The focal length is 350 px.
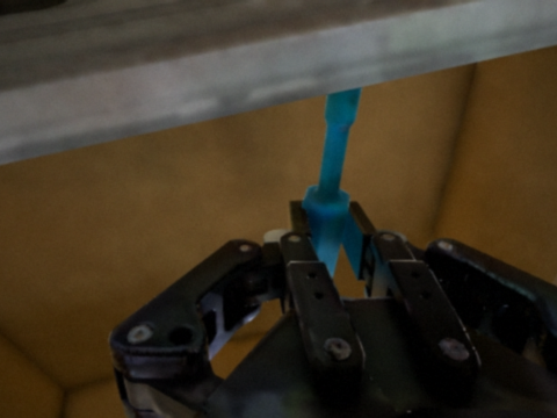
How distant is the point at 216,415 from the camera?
0.228ft

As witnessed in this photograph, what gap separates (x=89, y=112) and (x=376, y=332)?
0.087 m

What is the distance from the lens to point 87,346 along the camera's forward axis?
299 mm

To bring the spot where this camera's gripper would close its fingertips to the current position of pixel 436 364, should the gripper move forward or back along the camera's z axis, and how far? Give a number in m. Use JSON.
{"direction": "back", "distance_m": 0.101}

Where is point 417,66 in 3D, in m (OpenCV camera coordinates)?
(0.037, -0.038, 0.095)

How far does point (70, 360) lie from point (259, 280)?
0.271 m

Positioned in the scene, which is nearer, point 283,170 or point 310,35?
point 310,35

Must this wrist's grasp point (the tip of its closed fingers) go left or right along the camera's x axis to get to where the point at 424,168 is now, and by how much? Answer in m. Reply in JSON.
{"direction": "right", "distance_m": 0.093}

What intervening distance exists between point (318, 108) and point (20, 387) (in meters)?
0.306

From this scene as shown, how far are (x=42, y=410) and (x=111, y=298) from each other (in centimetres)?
11.9

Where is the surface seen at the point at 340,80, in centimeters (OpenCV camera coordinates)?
(1.6, -3.3, 9.2)

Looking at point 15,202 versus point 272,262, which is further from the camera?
point 15,202

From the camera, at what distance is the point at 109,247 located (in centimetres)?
24.3

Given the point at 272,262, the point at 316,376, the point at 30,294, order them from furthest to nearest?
the point at 30,294, the point at 272,262, the point at 316,376

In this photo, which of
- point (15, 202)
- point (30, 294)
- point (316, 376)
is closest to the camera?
point (316, 376)

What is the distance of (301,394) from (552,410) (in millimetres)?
50

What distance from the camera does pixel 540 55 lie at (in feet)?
0.632

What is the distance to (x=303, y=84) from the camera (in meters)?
0.090

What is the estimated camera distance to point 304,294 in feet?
0.305

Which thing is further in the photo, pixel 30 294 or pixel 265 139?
pixel 30 294

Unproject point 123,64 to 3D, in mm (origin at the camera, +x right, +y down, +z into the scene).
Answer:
(-34, -32, 77)

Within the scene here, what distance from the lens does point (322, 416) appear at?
0.226 feet

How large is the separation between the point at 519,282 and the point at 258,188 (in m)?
0.169

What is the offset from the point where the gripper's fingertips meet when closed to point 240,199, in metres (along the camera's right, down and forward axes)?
(-0.048, -0.012, 0.073)

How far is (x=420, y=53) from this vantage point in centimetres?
9.4

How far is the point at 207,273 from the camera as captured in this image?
0.356 feet

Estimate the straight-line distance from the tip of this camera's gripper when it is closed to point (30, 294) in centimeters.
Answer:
21.8
